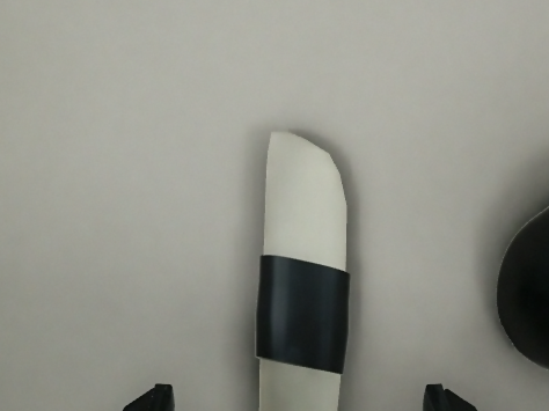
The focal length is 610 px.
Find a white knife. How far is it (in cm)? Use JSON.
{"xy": [304, 324], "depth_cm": 14.0}
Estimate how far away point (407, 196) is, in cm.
16.1
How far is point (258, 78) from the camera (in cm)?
16.9
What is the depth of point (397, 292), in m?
0.156
